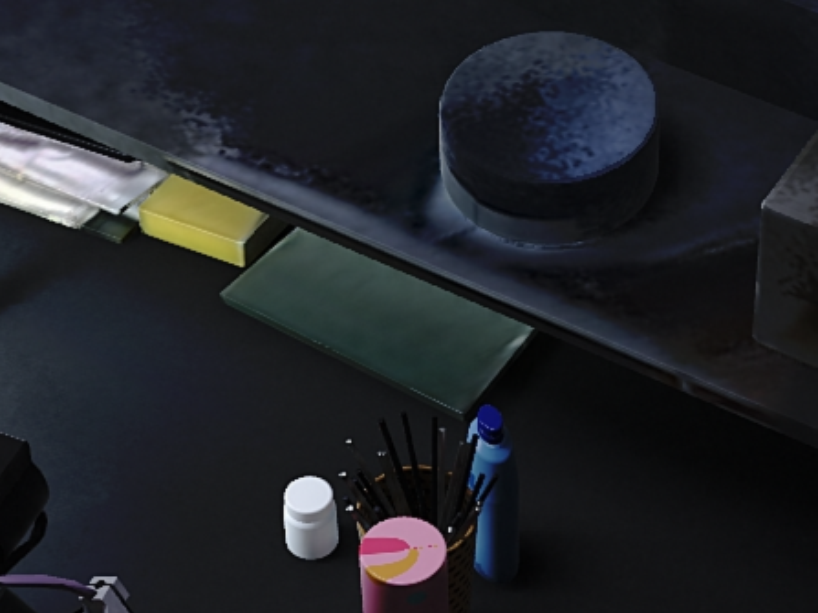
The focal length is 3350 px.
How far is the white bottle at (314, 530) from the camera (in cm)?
214.9
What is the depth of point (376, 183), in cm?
215.4
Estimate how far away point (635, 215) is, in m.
2.126
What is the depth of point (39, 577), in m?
1.880
